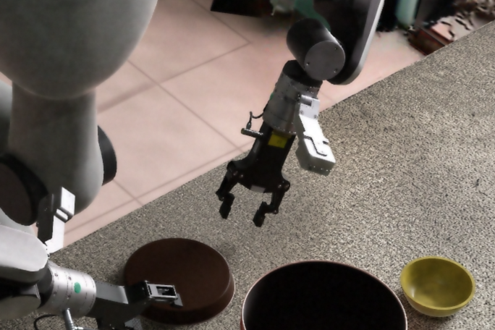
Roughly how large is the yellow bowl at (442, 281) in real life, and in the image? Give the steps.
Actual span ≈ 10.4 cm
Edges: (400, 286), (475, 286)
Span in pixels = 475 - 400 = 75 px
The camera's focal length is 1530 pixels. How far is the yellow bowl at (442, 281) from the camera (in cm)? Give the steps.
Distance = focal length × actual span / span in pixels = 1530 × 10.4 / 75 = 212.2 cm
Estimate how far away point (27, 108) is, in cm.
200.2
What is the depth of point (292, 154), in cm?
231.4
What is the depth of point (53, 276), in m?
1.779
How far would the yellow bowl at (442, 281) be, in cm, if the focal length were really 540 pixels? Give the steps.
Distance = focal length × actual span / span in pixels = 540 × 10.4 / 75 = 74.9 cm
